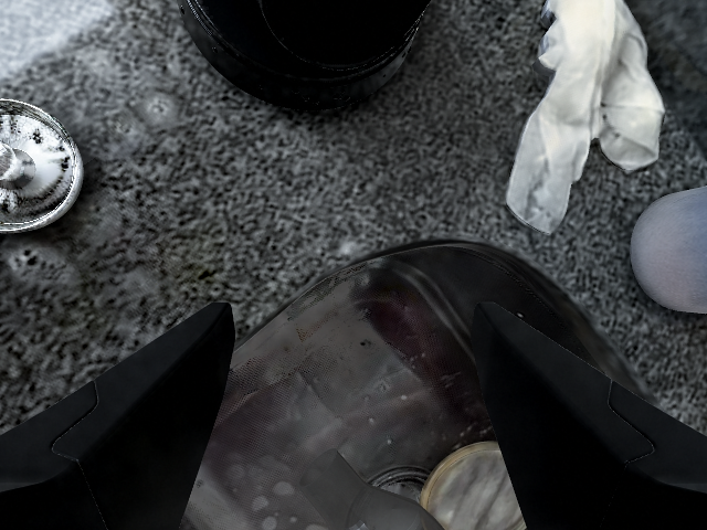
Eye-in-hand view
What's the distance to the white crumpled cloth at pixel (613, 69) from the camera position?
20.1 cm
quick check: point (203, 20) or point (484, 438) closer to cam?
Point (203, 20)
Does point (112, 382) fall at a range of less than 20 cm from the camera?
Yes
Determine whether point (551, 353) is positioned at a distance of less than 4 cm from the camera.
No
